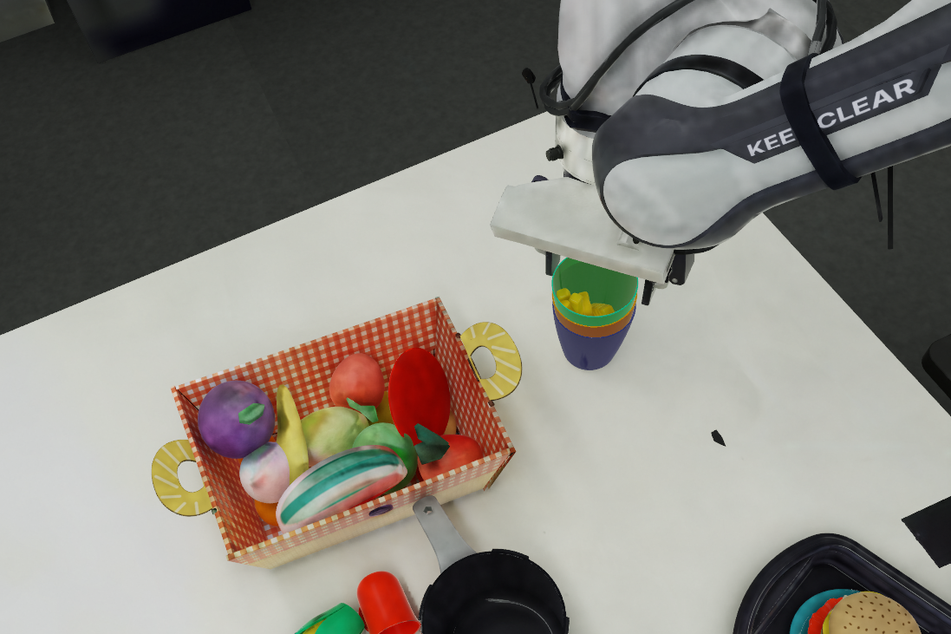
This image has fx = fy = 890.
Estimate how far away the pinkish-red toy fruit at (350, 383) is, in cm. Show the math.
Actual size ≈ 5.1 cm
Opposite edges: (331, 379), (383, 391)
Apparent size = sqrt((383 - 331)^2 + (391 - 379)^2) = 53 px
Distance from the camera = focal length * actual size / apparent size = 890 * 5.1 / 53 = 85.6 cm
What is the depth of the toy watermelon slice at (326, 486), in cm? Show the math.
Actual size ≈ 11.5 cm
Opposite edges: (276, 506), (401, 459)
Apparent size = sqrt((401 - 276)^2 + (506 - 459)^2) = 134 px
Distance from the camera = focal length * actual size / apparent size = 890 * 11.5 / 134 = 76.4 cm
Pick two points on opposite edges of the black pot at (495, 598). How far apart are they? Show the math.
Actual size ≈ 11.4 cm
Opposite edges: (419, 608), (563, 601)
Apparent size = sqrt((563 - 419)^2 + (608 - 601)^2) = 144 px
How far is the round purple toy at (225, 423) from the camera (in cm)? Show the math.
Actual size ≈ 6.9 cm
Opposite edges: (202, 439), (267, 397)
Apparent size = sqrt((267 - 202)^2 + (439 - 397)^2) = 77 px
Distance from the camera = focal length * actual size / apparent size = 890 * 6.9 / 77 = 79.8 cm
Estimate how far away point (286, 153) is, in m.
2.220
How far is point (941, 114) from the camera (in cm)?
39.9
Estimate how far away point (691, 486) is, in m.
0.825
